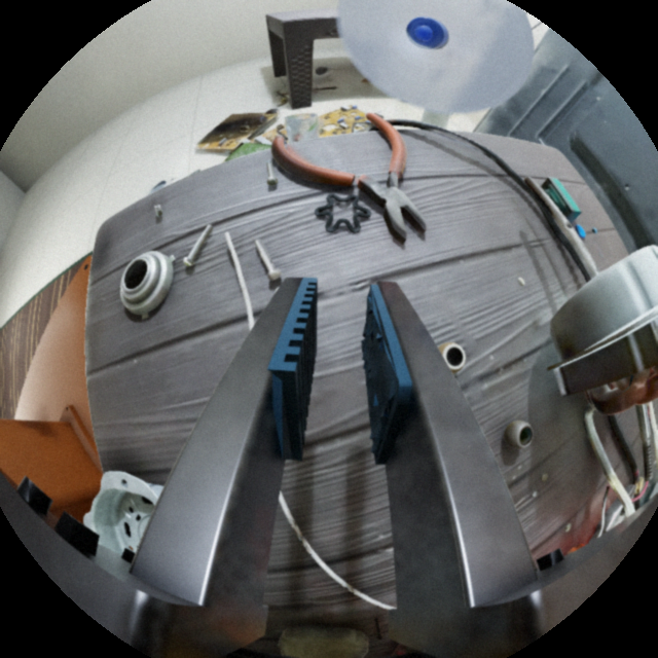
Which lies at the greater depth: the red handled cutting pliers at (385, 196) or the thin white wire at (346, 586)?
Answer: red handled cutting pliers
Along the viewing direction, how far away is the silver stepped ring at (140, 305) (inches)? Digits only.
Answer: 4.8
which is deeper pixel (321, 231) or the silver motor at (599, 323)
Answer: pixel (321, 231)
Let me know the depth of pixel (282, 584). (in inches) Digits only.
Answer: 3.5
Can you tell if pixel (538, 232) is more than 4 inches away from the camera?
Answer: yes
i need the depth for pixel (358, 399)
(in inches) Digits only.
Answer: 4.6
